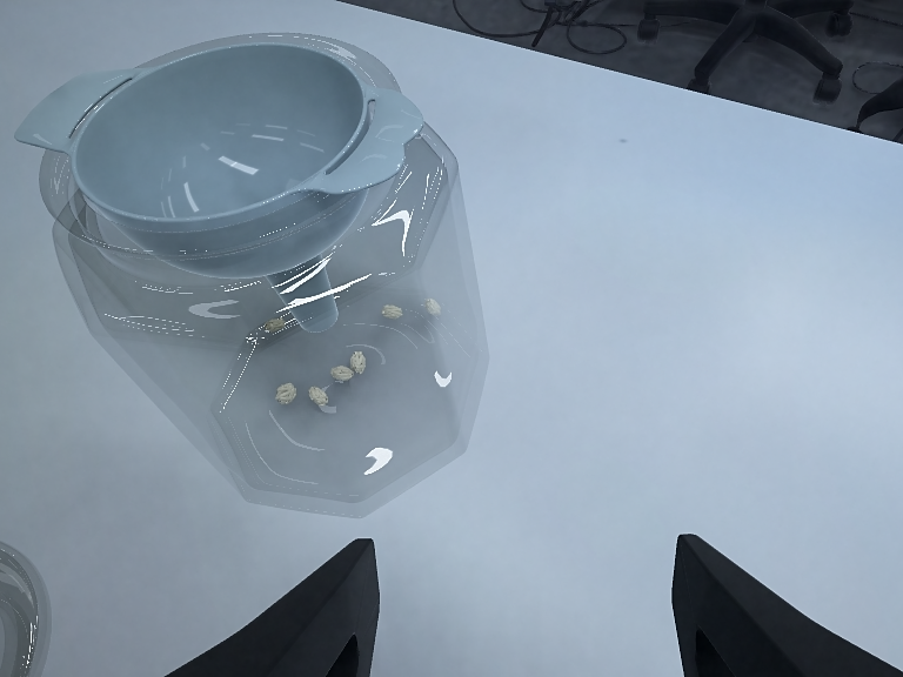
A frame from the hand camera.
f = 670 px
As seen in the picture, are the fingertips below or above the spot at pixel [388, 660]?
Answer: The fingertips appear above the spot at pixel [388, 660] in the picture.
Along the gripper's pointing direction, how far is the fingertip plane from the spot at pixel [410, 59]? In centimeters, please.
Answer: Approximately 40.1 cm.
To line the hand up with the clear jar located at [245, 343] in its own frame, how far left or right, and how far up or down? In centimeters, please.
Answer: You'd move 7.0 cm to the left and 1.1 cm up.
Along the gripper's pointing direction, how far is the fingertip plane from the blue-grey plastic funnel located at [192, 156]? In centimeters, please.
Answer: Approximately 13.6 cm.
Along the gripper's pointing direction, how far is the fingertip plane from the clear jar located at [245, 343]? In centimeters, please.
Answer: Approximately 7.0 cm.
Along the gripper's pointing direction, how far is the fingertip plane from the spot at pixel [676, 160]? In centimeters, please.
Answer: Approximately 29.6 cm.
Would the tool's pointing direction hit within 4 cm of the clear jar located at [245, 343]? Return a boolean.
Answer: false
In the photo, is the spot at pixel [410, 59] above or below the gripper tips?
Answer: The spot at pixel [410, 59] appears above the gripper tips in the photo.
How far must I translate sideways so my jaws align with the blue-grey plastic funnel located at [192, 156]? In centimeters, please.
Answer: Something like 10.6 cm to the left.
